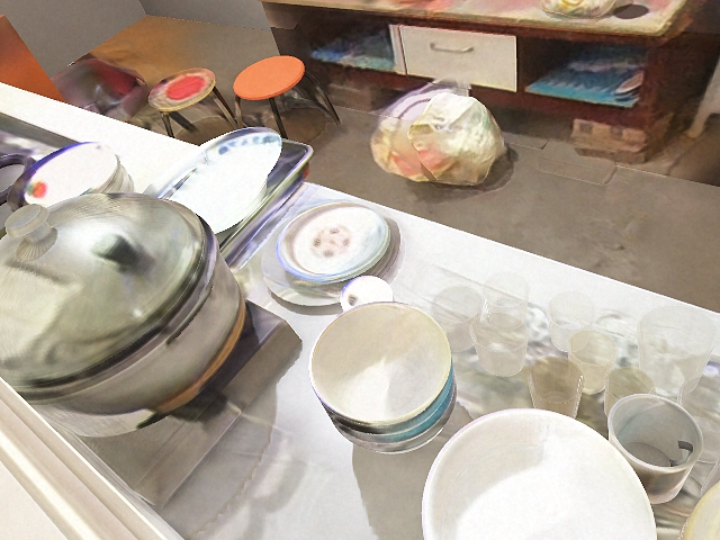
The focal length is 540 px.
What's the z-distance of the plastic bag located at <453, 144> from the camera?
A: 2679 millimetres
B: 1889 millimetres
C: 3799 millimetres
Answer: B
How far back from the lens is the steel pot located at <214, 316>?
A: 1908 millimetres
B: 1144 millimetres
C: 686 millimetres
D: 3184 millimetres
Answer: C
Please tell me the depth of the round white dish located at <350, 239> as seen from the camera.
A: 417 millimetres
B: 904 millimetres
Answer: B
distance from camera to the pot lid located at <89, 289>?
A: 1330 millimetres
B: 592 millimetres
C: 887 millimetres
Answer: B
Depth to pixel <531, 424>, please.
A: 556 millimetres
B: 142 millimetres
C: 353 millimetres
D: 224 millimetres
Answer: A
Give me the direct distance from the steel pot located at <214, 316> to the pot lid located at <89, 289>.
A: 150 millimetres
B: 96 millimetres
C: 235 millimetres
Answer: A
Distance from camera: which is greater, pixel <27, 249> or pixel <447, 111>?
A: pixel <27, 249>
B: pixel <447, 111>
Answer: B
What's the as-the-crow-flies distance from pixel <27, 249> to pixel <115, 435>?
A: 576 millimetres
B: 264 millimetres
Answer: B
